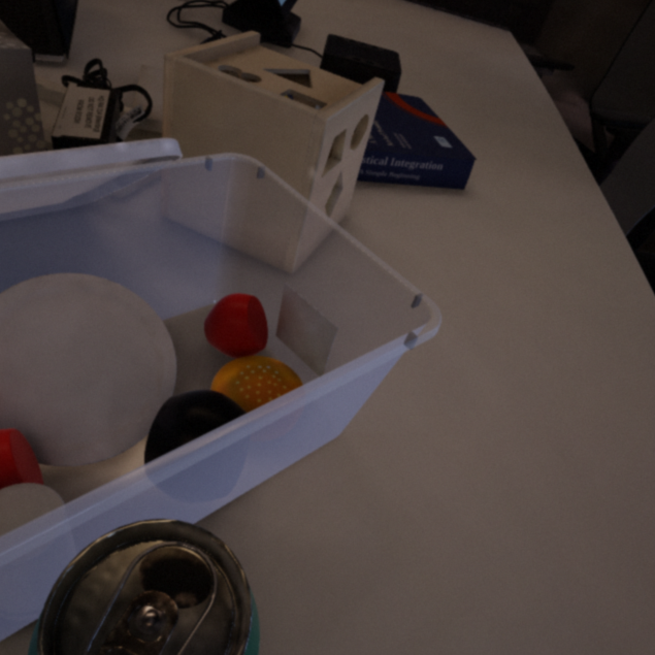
Input: Which is nearer to the camera, would you say: pixel (x=452, y=223) or pixel (x=533, y=405)?
Output: pixel (x=533, y=405)
Input: Which is nearer to the camera, would you say: pixel (x=558, y=392) or pixel (x=323, y=554)?
Output: pixel (x=323, y=554)
Input: Which is nearer to the camera, would you say: pixel (x=603, y=618) or pixel (x=327, y=208)?
Output: pixel (x=603, y=618)
Input: distance from camera to pixel (x=391, y=425)?
Output: around 37.0cm
Input: How far would I have to move to get from pixel (x=327, y=208) to pixel (x=533, y=405) in a straight line?
Output: around 25.6cm
Input: Length of the straight line joining pixel (x=558, y=392) and pixel (x=603, y=618)?
Output: around 17.9cm
Input: Say how far pixel (x=452, y=223) is from pixel (x=323, y=554).
Output: around 43.2cm
